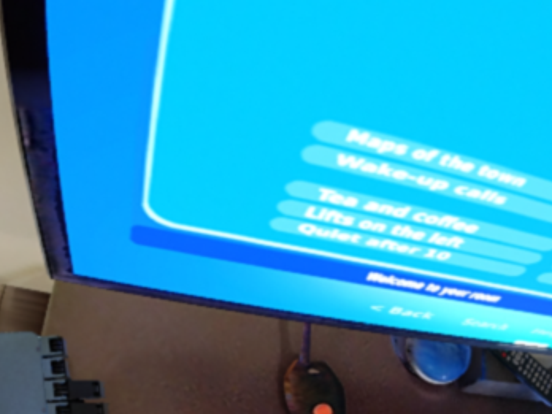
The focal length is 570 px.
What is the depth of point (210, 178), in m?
0.387
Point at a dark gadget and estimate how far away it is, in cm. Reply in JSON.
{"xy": [305, 381], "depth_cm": 79.3}
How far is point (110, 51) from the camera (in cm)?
28.7
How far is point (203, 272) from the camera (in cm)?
50.7
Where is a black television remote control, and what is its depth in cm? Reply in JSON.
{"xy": [521, 368], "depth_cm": 83.8}
